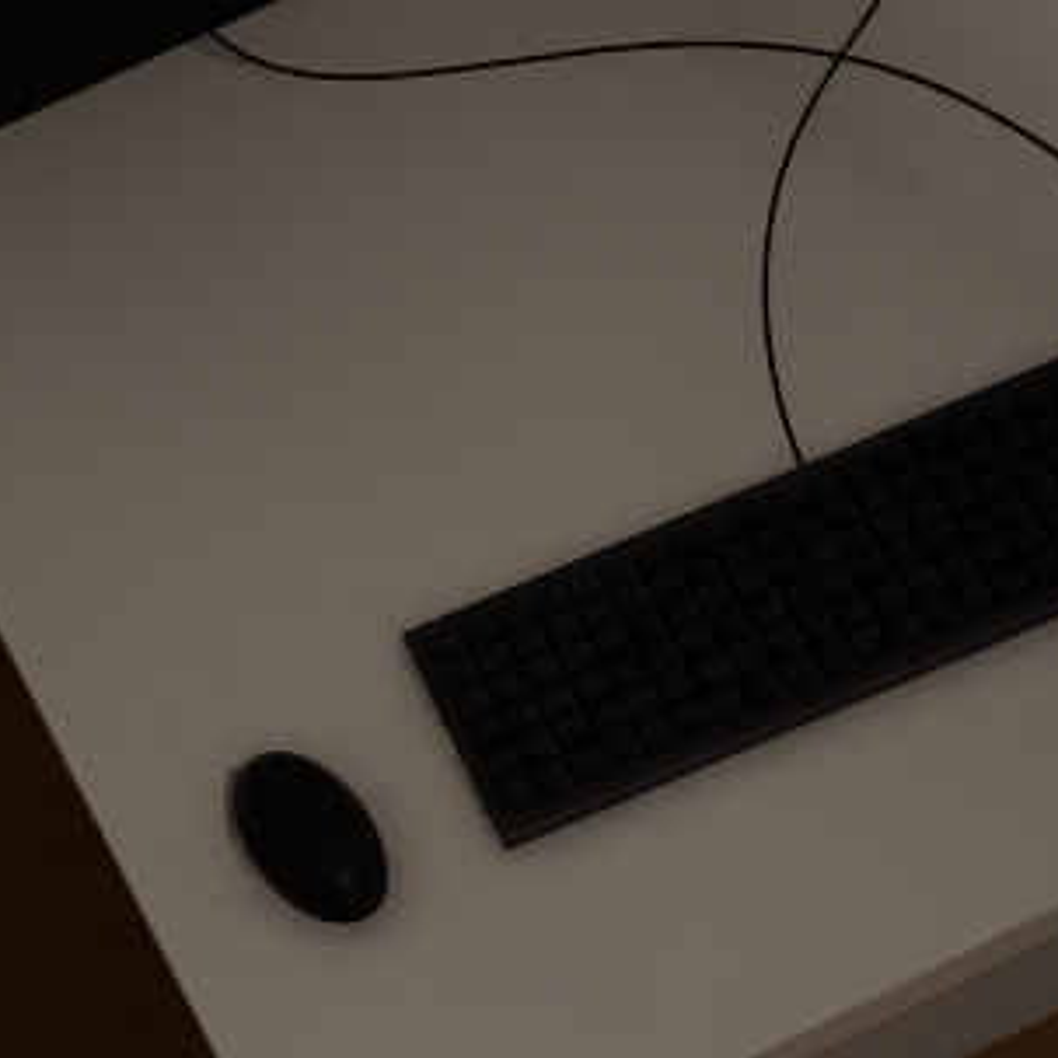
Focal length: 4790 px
<question>Can u tell how long the mouse is
Give it in m.</question>
<answer>0.10 m.</answer>
<question>Planning a pinch grasp: is the mouse narrower than the 0.04 m finger gap?</question>
<answer>No.</answer>
<question>Estimate how far from the lens the mouse is. Give it in m.</question>
<answer>2.33 m.</answer>
